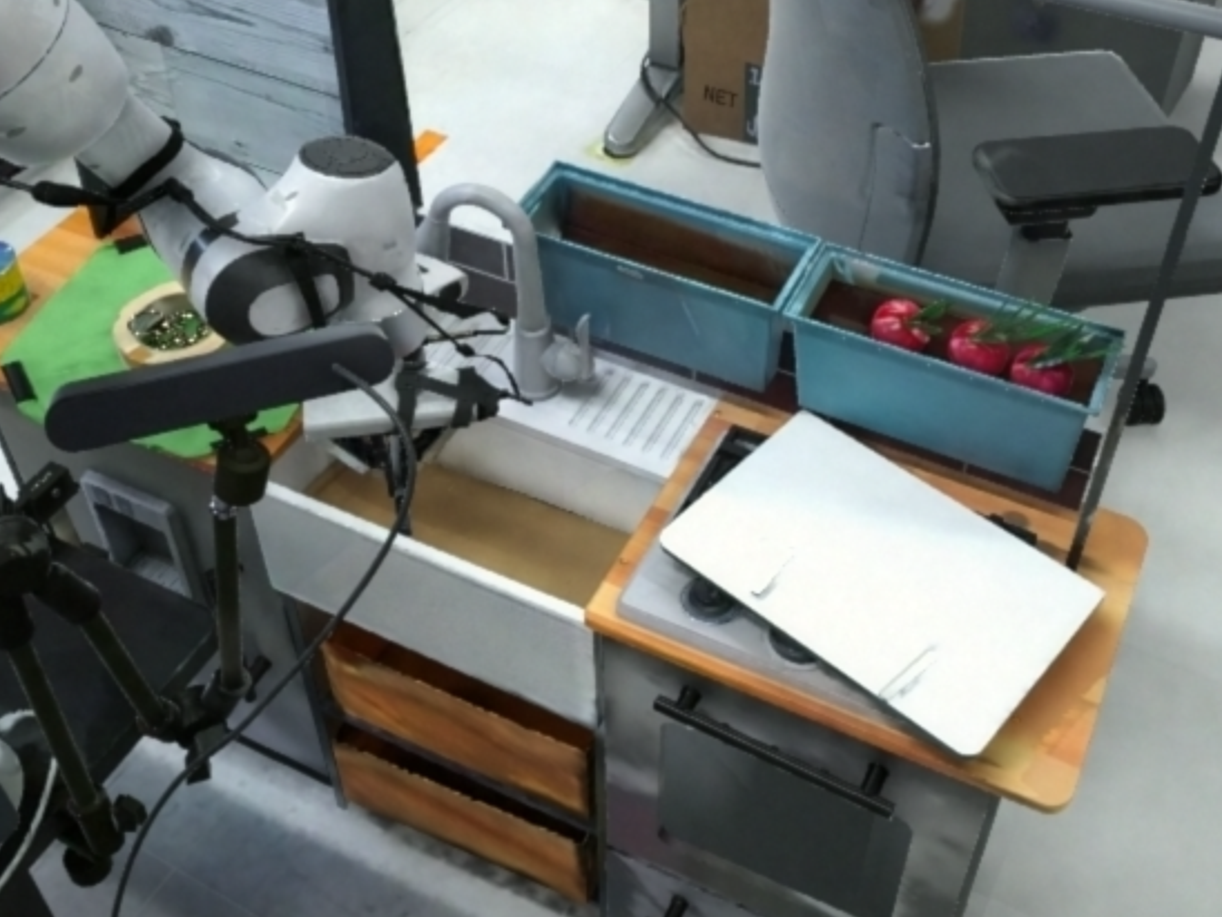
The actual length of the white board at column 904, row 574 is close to 29.6 cm.
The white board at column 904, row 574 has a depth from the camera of 113.8 cm.
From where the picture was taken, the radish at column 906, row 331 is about 117.0 cm away.
